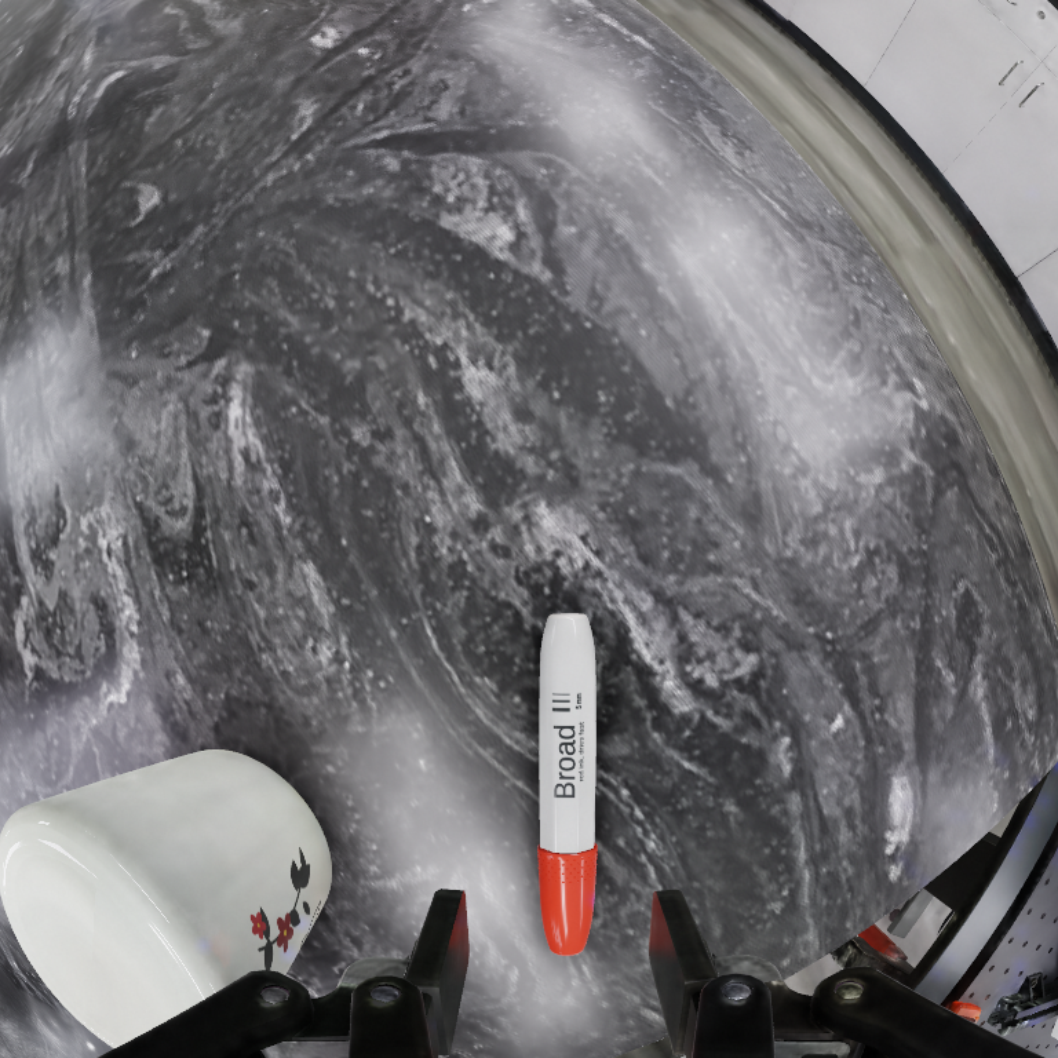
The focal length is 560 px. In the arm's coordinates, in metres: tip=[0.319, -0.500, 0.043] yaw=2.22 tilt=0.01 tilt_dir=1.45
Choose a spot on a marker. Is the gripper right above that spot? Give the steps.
Marker: at (561, 734)
Spot straight below the gripper: (557, 810)
Error right in the picture ≈ 0.002 m
Error up in the picture ≈ 0.029 m
Picture right, in the arm's axes = (cos(yaw), sin(yaw)) = (cos(2.22), sin(2.22)) = (-0.605, 0.797)
Picture up, in the arm's axes = (-sin(yaw), cos(yaw)) = (-0.797, -0.605)
Move = error right · picture right + error up · picture up = 0.002 · (-0.605, 0.797) + 0.029 · (-0.797, -0.605) = (-0.024, -0.016) m
Goal = tip + move = (0.319, -0.500) + (-0.024, -0.016) = (0.295, -0.516) m
Length of the move = √((-0.024)² + (-0.016)²) = 0.029 m
Lined up (within 0.02 m)? 0.029 ≥ 0.02, so no
